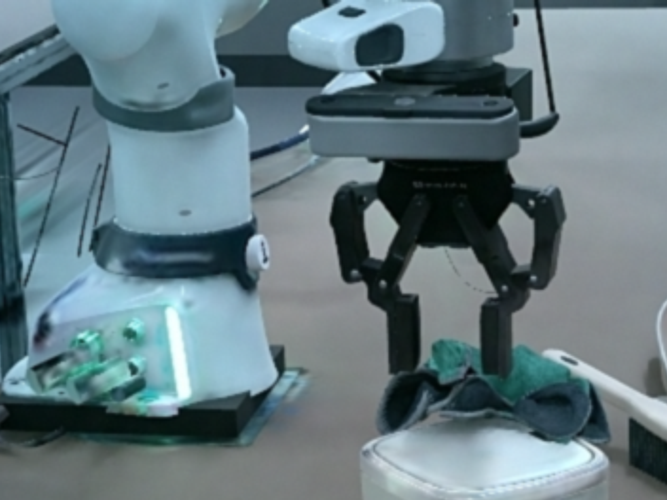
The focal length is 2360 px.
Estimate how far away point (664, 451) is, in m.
1.75
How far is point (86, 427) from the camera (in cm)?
188.5
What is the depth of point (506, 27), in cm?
138.1
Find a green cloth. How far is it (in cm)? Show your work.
Pixel: (529, 396)
Opposite edges: (386, 385), (600, 396)
Apparent span = sqrt((600 - 386)^2 + (396 - 385)^2) = 214 px
Real span: about 14.1 cm
Depth = focal length * real span / apparent span = 2360 * 14.1 / 214 = 155.5 cm
